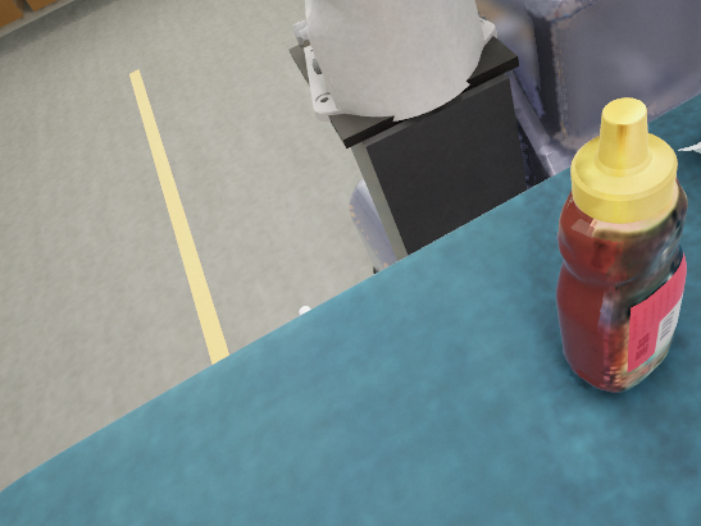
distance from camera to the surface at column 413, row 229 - 24.5 inches.
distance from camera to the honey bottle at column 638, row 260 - 9.5 inches.
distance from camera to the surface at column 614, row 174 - 9.0 inches.
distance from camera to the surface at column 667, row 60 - 25.0 inches.
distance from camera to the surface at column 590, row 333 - 11.0 inches.
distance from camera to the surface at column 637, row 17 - 23.2 inches.
